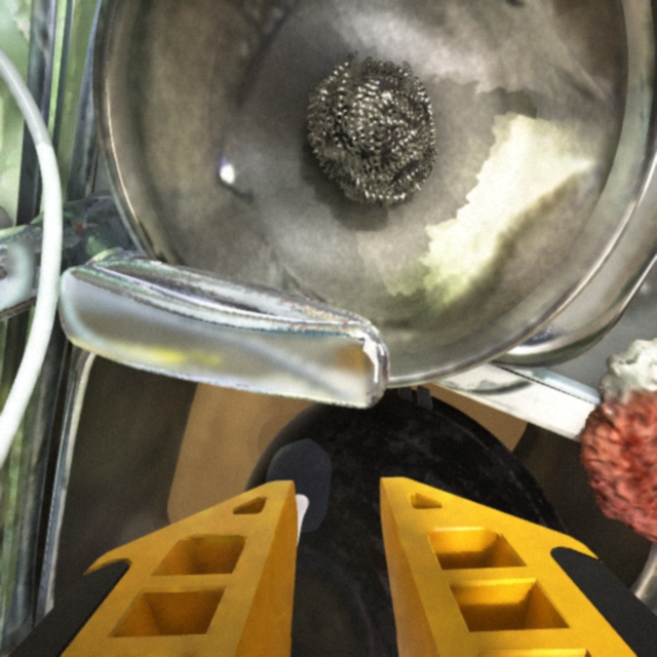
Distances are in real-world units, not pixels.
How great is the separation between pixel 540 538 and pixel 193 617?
5.0 cm

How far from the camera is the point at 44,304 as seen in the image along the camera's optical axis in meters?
0.16

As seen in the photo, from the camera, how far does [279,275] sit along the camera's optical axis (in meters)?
0.22

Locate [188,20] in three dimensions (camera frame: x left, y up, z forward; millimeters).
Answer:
(52, 115, 169)

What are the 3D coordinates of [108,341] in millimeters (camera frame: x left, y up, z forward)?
(76, -4, 156)

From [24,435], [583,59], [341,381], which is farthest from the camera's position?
[24,435]

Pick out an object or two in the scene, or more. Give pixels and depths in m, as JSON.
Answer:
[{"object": "grey steel wool scrubber", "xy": [376, 116], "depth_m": 0.171}, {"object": "thin hose", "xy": [24, 103], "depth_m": 0.166}, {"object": "chrome tap lever", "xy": [154, 337], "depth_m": 0.148}]

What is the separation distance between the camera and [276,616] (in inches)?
2.79

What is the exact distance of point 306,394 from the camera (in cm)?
13.8

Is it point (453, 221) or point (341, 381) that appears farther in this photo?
point (453, 221)

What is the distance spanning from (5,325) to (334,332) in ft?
0.69

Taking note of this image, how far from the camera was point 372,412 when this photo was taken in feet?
1.15

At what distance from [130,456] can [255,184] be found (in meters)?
0.29

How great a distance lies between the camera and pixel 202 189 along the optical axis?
0.665ft

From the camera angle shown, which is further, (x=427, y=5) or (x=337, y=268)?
(x=337, y=268)

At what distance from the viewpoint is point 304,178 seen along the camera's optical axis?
0.22m

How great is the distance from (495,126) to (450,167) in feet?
0.08

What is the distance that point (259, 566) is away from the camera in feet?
0.21
